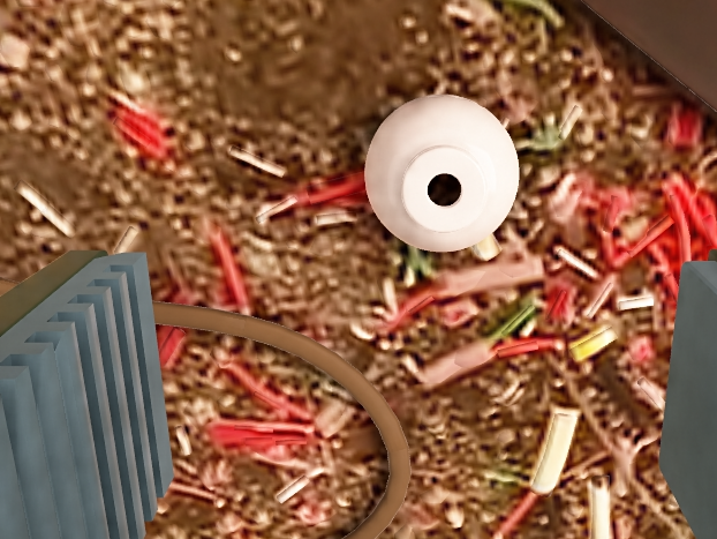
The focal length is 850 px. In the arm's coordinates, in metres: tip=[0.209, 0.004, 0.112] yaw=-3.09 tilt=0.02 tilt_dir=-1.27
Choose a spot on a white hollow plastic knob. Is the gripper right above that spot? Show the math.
White hollow plastic knob: at (407, 149)
Where the gripper would land: (413, 183)
Offset right in the image ≈ -0.002 m
Offset up in the image ≈ 0.006 m
Image right, in the arm's axes = (cos(yaw), sin(yaw)) = (cos(-3.09), sin(-3.09)) = (-0.999, -0.052)
Image up, in the arm's axes = (-sin(yaw), cos(yaw)) = (0.052, -0.999)
Move = offset right · image right + offset up · image up = -0.002 · (-0.999, -0.052) + 0.006 · (0.052, -0.999) = (0.002, -0.006) m
Target = tip + move = (0.209, 0.004) + (0.002, -0.006) = (0.211, -0.002) m
Length of the move = √(0.002² + (-0.006)²) = 0.006 m
Lined up (within 0.02 m)? 0.006 < 0.02, so yes
